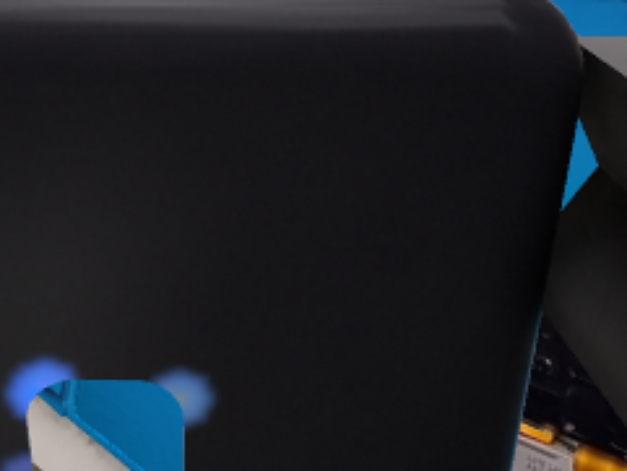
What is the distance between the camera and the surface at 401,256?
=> Depth: 9 centimetres.
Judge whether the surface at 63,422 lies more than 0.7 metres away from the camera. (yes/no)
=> no
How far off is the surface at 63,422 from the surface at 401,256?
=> 46 centimetres or so.
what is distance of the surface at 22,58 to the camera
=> Roughly 8 centimetres.
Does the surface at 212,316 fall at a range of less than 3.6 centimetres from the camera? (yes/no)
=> no
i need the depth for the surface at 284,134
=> The surface at 284,134 sits about 8 centimetres away.
